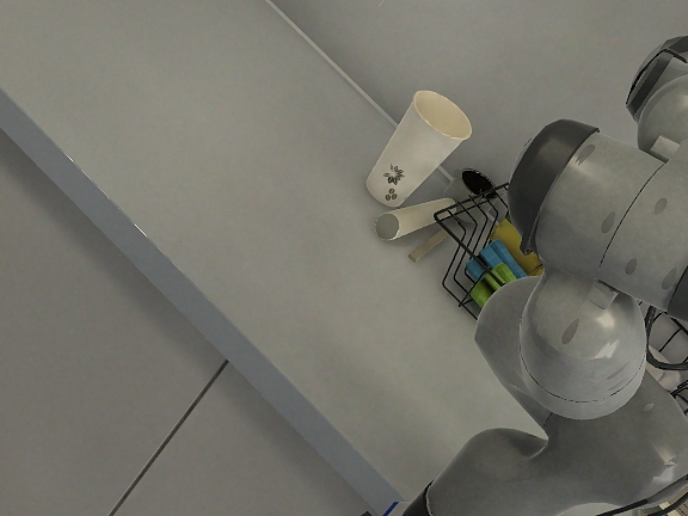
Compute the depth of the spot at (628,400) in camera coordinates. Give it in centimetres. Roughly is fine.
Close to 223 centimeters.
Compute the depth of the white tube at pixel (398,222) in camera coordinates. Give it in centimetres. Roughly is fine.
Close to 294 centimeters.
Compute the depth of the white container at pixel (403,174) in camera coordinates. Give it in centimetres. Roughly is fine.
Close to 298 centimeters.
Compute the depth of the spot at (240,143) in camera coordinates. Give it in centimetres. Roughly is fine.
Close to 293 centimeters.
